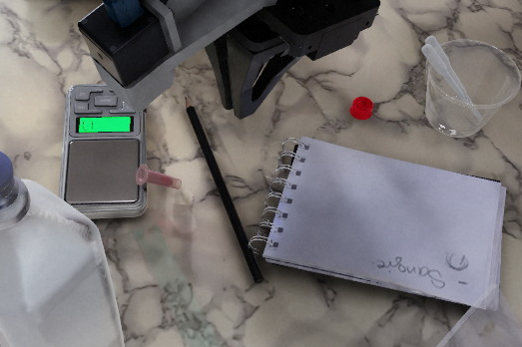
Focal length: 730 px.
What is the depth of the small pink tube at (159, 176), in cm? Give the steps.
True size: about 3.3 cm
Opposite edges: (135, 174), (179, 178)
Size in the image = sqrt((179 - 135)^2 + (178 - 174)^2) = 44 px
Distance from the camera = focal length * true size / size in the image = 730 * 3.3 / 44 = 54.8 cm
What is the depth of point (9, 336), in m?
0.326
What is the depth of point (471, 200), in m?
0.521
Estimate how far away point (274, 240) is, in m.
0.498
